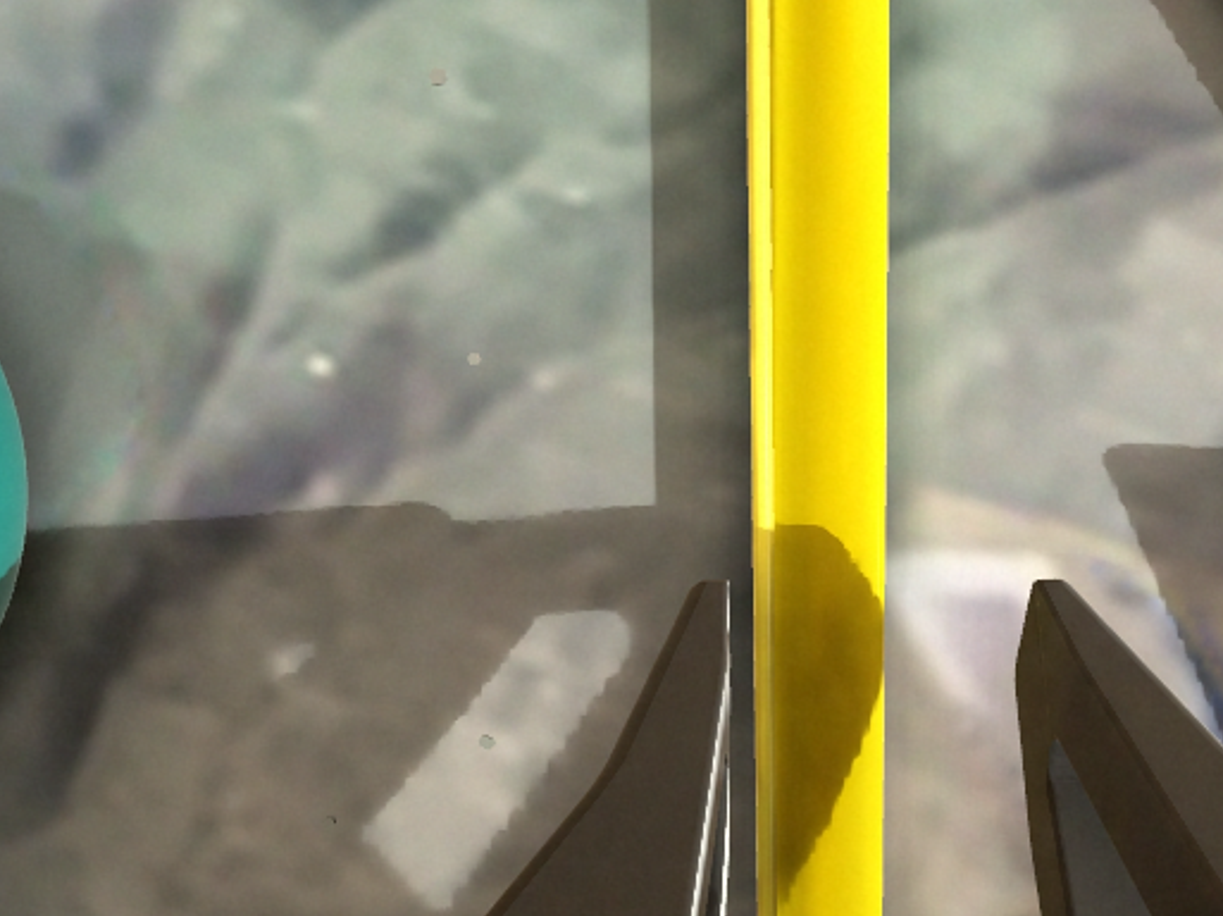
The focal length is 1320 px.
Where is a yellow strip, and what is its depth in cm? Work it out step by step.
Location: (845, 87)
Edge pixels: (751, 493), (884, 493)
Span in pixels = 884 - 751 = 133 px
Real span ≈ 1.4 cm
Depth = focal length · real span / span in pixels = 1320 · 1.4 / 133 = 13.9 cm
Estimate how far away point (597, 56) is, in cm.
14.7
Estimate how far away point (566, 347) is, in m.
0.148
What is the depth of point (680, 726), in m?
0.097
